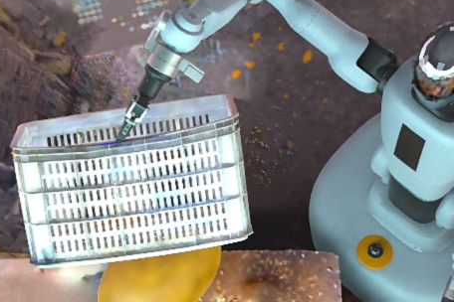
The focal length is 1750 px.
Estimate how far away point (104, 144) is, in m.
3.956
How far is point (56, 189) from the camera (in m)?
3.985
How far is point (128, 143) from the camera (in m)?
3.972
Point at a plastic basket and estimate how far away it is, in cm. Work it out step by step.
Position in the image: (228, 207)
Edge pixels: (20, 198), (243, 166)
Size in the image = √((243 - 20)² + (198 - 166)²) = 225 px
Real size ≈ 51.5 cm
Depth = focal length · real size / size in the image = 1750 · 51.5 / 225 = 400.6 cm
